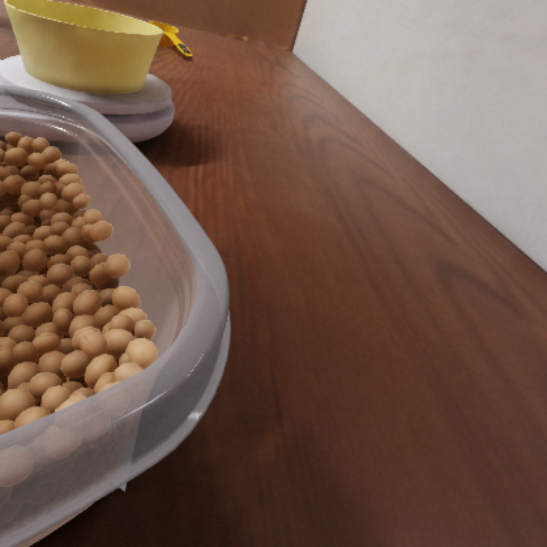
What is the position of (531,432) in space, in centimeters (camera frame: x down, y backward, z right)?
(6.0, -19.6, 10.2)

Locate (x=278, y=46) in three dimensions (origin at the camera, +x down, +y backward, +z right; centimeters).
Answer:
(-70.1, -106.6, -1.1)

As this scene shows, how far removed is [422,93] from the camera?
489 mm

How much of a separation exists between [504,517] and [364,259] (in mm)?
143

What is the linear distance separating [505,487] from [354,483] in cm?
6.0

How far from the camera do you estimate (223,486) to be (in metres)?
0.132

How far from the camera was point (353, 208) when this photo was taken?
0.324 meters

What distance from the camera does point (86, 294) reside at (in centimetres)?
10.3

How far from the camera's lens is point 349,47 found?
0.707 meters

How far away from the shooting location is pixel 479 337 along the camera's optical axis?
0.782 feet

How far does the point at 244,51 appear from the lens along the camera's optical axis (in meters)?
0.873

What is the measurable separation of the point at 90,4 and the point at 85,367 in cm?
123.2

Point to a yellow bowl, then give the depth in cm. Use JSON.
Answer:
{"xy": [48, 34], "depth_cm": 22.0}

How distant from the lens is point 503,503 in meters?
0.164
